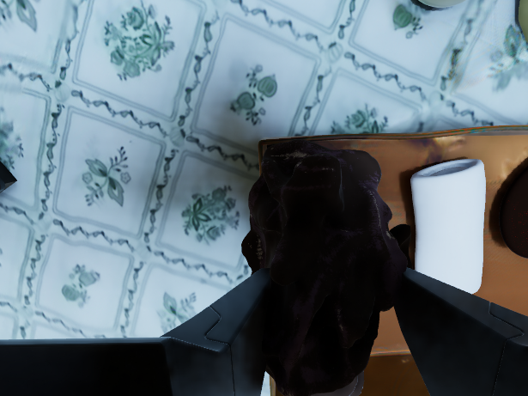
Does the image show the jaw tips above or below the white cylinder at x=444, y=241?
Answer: below
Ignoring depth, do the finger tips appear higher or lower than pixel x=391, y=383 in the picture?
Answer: higher
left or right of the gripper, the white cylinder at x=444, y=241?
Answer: right
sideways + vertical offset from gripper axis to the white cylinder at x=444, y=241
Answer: 10.7 centimeters right and 3.9 centimeters down
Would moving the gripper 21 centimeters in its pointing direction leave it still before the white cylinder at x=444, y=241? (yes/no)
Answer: no
